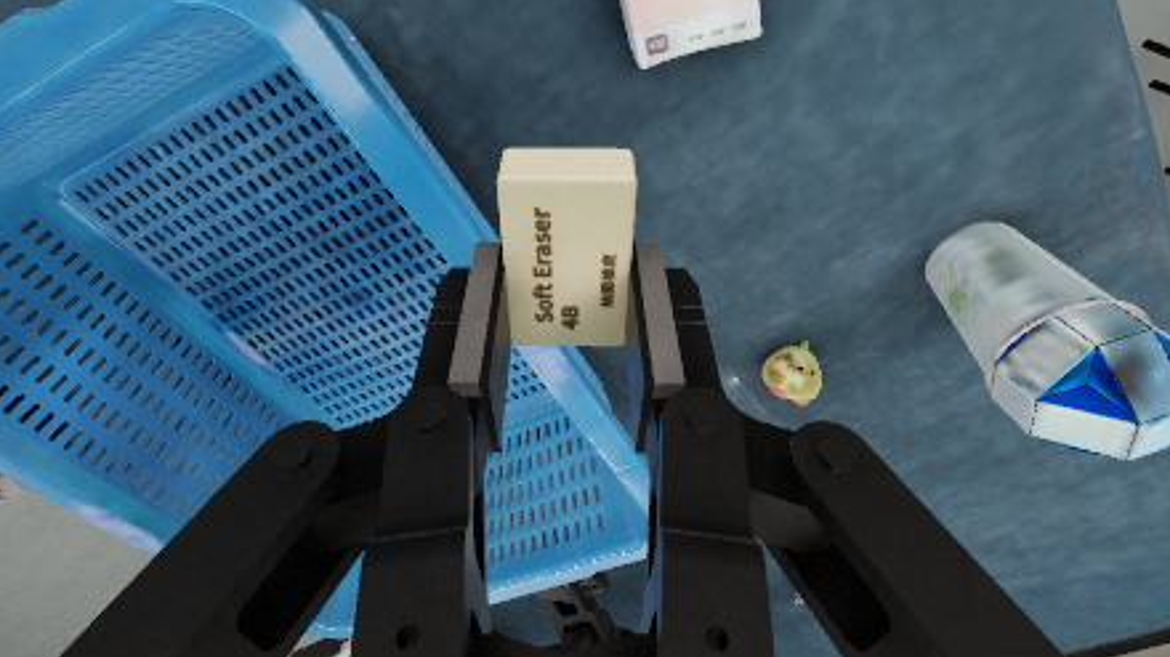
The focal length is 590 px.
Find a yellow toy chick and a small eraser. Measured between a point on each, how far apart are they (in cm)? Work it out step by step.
Yellow toy chick: at (799, 365), depth ≈ 36.5 cm
Small eraser: at (562, 299), depth ≈ 12.0 cm
Offset in the image plane ≈ 15.4 cm
Depth offset = 36.5 - 12.0 = 24.5 cm
Distance = √(offset in the image plane² + depth offset²) = √(15.4² + 24.5²) = 28.9 cm
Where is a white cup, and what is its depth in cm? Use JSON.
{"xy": [987, 272], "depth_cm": 30.5}
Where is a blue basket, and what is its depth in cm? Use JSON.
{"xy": [70, 70], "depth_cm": 16.9}
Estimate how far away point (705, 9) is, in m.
0.24
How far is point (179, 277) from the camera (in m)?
0.34
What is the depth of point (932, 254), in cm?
34.4
